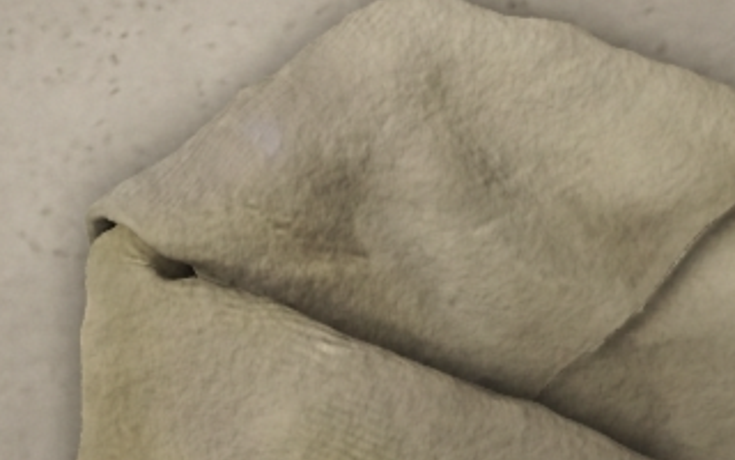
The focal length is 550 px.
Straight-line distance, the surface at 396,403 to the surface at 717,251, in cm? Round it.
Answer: Looks like 8cm.
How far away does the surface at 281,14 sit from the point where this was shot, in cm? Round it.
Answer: It's 14cm away.
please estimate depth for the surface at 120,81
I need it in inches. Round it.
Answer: Around 5in.
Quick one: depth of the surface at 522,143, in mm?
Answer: Roughly 121mm from the viewpoint.
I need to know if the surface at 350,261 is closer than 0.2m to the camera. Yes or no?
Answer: Yes
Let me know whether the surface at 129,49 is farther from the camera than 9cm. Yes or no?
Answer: Yes
